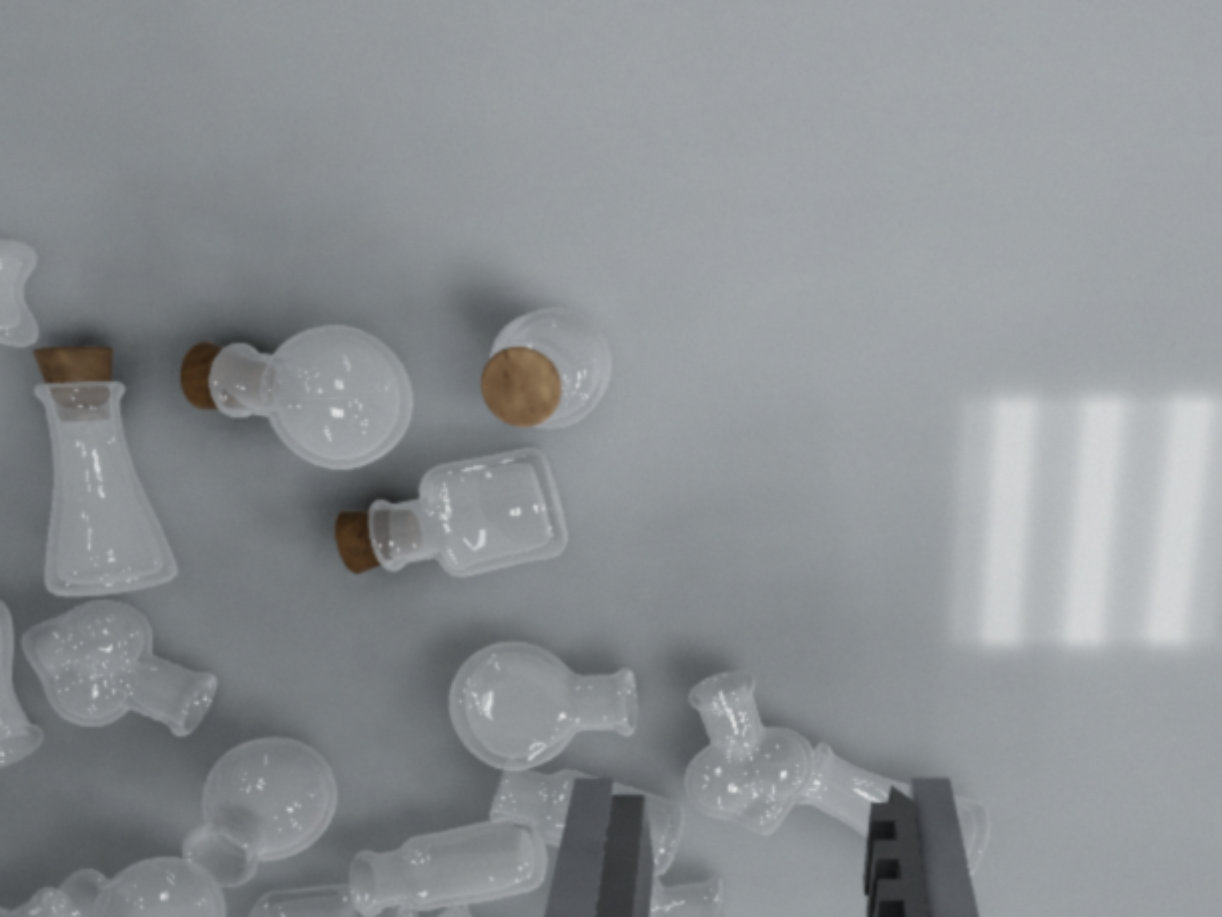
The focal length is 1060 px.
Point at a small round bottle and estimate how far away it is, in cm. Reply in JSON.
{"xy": [251, 795], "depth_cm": 15.1}
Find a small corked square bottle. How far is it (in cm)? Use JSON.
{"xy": [462, 530], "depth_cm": 14.5}
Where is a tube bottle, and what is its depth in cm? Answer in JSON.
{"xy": [476, 853], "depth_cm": 16.1}
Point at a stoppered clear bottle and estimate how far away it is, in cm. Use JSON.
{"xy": [111, 504], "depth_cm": 14.3}
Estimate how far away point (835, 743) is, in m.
0.17
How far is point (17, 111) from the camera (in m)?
0.14
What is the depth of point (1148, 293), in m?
0.14
